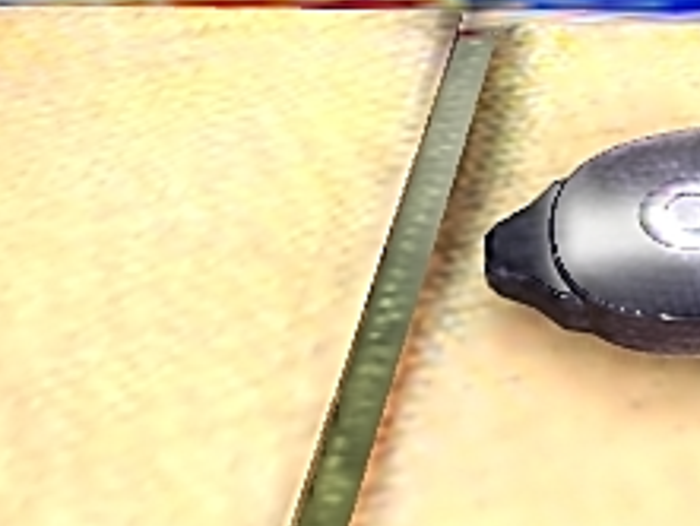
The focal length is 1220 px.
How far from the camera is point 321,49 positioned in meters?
0.402

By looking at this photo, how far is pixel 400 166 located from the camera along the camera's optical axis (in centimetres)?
35.2

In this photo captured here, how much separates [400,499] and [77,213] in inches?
5.69

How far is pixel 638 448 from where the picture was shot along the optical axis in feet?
0.876

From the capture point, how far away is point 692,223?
28.7 centimetres

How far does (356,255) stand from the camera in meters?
0.331

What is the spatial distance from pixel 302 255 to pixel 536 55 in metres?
0.101

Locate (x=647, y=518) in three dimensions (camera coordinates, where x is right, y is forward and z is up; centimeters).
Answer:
(6.3, 25.5, -5.4)

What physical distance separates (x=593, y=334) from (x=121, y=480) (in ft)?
0.369

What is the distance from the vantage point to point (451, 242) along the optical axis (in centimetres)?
32.5

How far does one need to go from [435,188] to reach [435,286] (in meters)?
0.042

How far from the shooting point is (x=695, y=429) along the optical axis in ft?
0.875

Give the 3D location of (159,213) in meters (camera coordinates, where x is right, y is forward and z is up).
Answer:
(-0.052, 0.360, 0.014)

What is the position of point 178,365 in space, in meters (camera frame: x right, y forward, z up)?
(-0.041, 0.317, -0.025)

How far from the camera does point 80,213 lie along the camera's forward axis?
36.8cm

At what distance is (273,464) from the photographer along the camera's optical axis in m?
0.289
